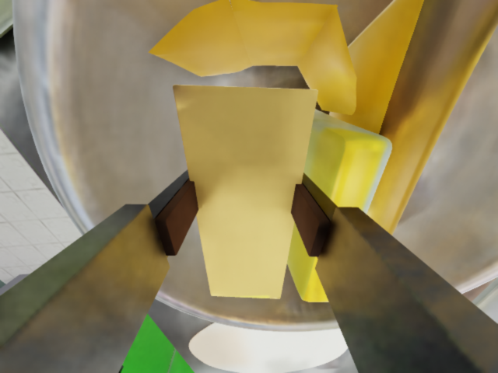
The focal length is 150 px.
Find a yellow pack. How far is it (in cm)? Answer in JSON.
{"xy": [271, 26], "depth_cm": 6.3}
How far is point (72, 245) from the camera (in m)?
0.03
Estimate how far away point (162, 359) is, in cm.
109.0
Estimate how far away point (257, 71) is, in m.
0.14
